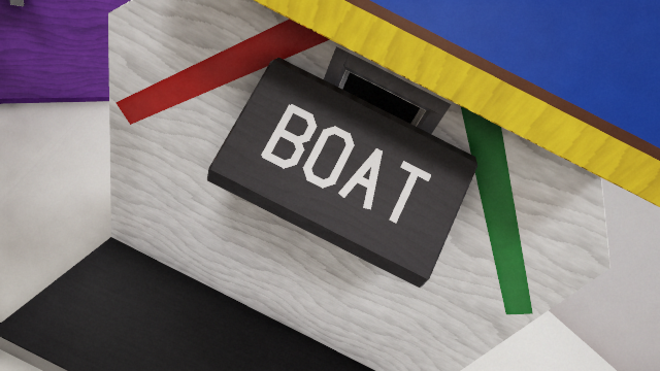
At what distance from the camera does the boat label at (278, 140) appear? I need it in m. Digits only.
0.088
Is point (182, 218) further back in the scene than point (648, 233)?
no
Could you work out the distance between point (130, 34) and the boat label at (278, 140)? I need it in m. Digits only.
0.065
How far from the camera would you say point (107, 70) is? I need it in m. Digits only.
0.252
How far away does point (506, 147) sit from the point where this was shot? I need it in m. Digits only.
0.092
